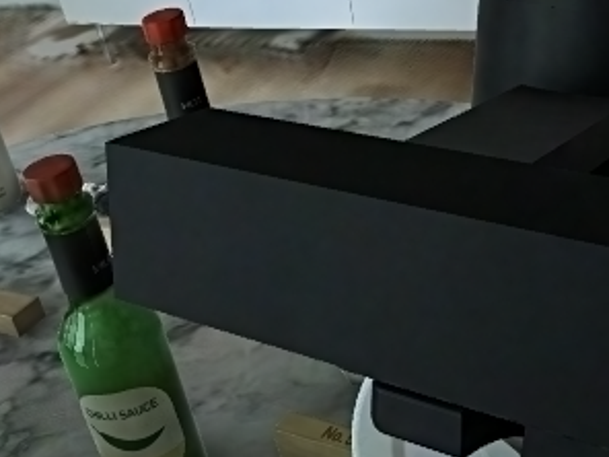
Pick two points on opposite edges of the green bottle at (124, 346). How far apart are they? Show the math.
True span ≈ 4.7 cm
Edges: (65, 367), (164, 333)
Span in pixels = √((164 - 65)² + (367 - 333)²) = 105 px
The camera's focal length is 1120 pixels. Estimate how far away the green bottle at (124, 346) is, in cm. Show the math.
Depth = focal length · true span / span in pixels = 1120 · 4.7 / 105 = 50.1 cm
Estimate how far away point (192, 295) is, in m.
0.17
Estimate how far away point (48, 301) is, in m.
0.74
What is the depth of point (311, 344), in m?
0.15
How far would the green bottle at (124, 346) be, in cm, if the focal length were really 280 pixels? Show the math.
Depth = focal length · true span / span in pixels = 280 · 4.7 / 105 = 12.5 cm
